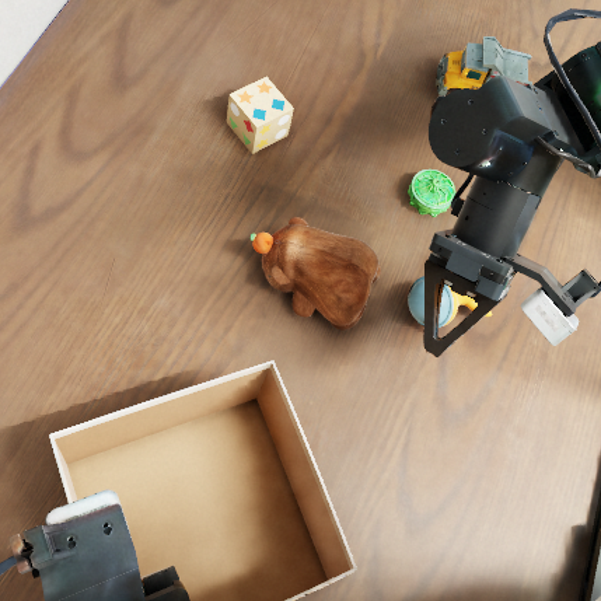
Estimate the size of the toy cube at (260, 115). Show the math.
True size ≈ 7.1 cm
Edges: (239, 89), (279, 139)
Size in pixels = √((279 − 239)² + (139 − 89)²) = 64 px
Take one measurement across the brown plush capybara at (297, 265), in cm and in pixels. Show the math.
True size ≈ 12.4 cm
Edges: (253, 249), (370, 292)
Size in pixels = √((370 − 253)² + (292 − 249)²) = 125 px
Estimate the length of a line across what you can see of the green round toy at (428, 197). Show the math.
True size ≈ 5.3 cm
Edges: (420, 214), (441, 172)
Size in pixels = √((441 − 420)² + (214 − 172)²) = 47 px
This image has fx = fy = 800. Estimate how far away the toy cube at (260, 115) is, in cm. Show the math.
Distance = focal length × true size / size in pixels = 800 × 7.1 / 64 = 88.8 cm
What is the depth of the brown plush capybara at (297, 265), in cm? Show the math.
Distance = focal length × true size / size in pixels = 800 × 12.4 / 125 = 79.4 cm
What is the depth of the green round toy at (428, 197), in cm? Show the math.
Distance = focal length × true size / size in pixels = 800 × 5.3 / 47 = 90.2 cm
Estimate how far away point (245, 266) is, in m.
0.821
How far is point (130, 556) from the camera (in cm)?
46.3
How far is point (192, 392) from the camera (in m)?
0.663
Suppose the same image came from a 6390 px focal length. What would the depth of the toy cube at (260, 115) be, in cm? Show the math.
Distance = focal length × true size / size in pixels = 6390 × 7.1 / 64 = 708.9 cm
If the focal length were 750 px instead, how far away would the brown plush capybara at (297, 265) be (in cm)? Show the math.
Distance = focal length × true size / size in pixels = 750 × 12.4 / 125 = 74.4 cm
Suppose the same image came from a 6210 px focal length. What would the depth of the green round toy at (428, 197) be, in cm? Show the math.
Distance = focal length × true size / size in pixels = 6210 × 5.3 / 47 = 700.3 cm
